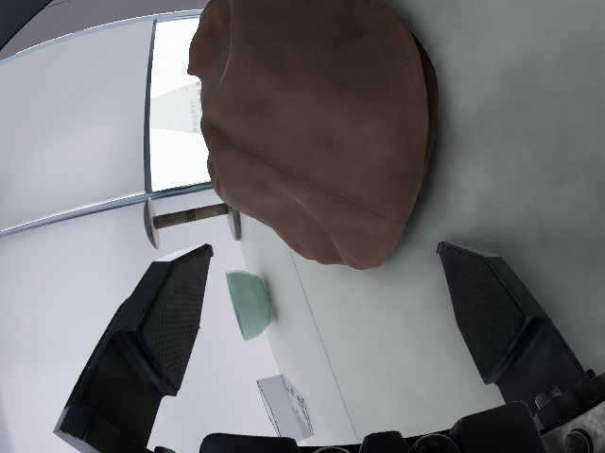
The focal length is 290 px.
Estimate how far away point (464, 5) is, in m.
0.069
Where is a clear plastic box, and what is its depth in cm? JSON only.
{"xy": [292, 413], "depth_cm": 41.9}
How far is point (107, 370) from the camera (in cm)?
4.4
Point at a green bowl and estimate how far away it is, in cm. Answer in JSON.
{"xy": [254, 298], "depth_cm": 45.1}
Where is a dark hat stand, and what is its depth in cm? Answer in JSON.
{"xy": [200, 211], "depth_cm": 65.3}
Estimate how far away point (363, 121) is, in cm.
9.1
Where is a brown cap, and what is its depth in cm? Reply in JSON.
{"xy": [316, 74], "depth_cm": 9.2}
